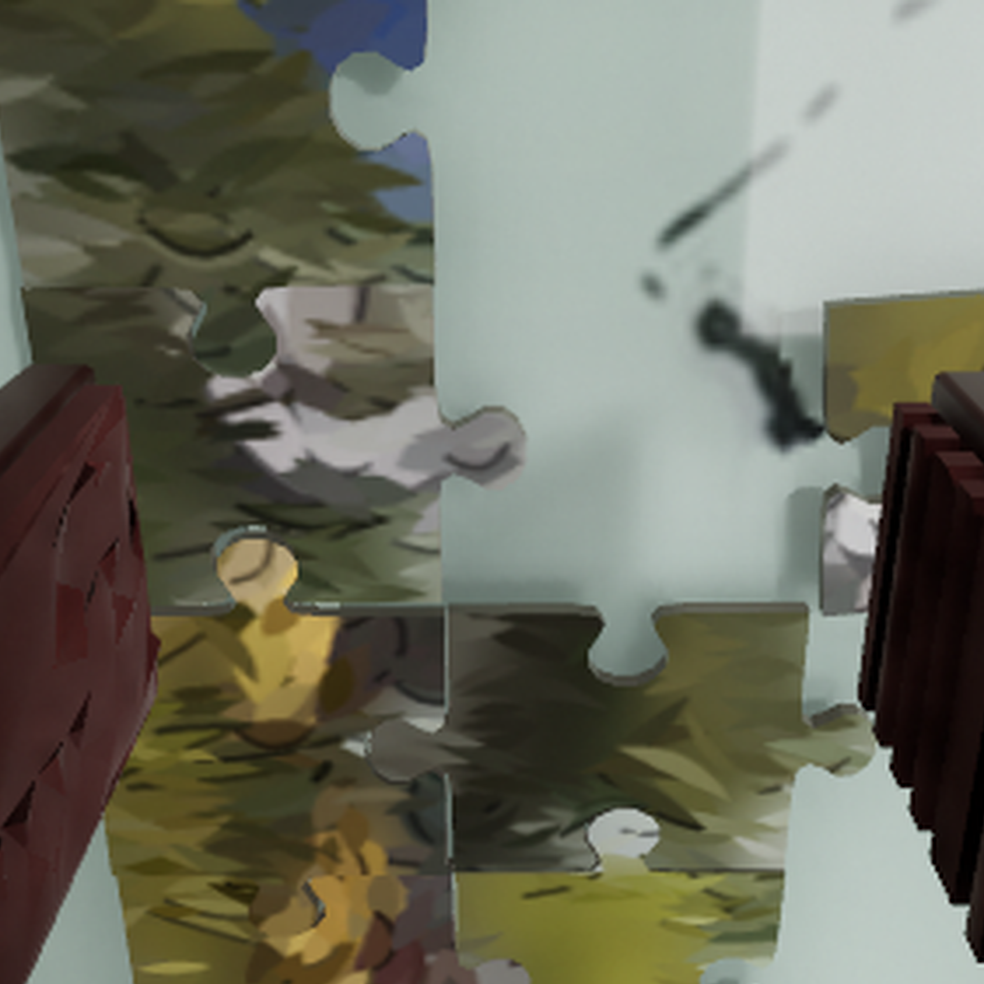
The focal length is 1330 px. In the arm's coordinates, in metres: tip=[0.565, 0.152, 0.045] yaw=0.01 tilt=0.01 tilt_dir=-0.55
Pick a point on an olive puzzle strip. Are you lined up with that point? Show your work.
Olive puzzle strip: pixel (110, 110)
Spot straight below the gripper: (512, 391)
Offset right in the picture: about -0.030 m
Offset up in the picture: about 0.022 m
Picture right, in the arm's axes = (cos(yaw), sin(yaw)) = (cos(0.01), sin(0.01)) = (1.000, 0.010)
Picture up, in the arm's axes = (-sin(yaw), cos(yaw)) = (-0.010, 1.000)
Move = offset right * picture right + offset up * picture up = -0.030 * (1.000, 0.010) + 0.022 * (-0.010, 1.000) = (-0.030, 0.022) m
Goal = tip + move = (0.565, 0.152) + (-0.030, 0.022) = (0.535, 0.174) m
Length of the move = sqrt((-0.030)^2 + 0.022^2) = 0.037 m
Lined up (within 0.02 m)? 0.037 >= 0.02, so no
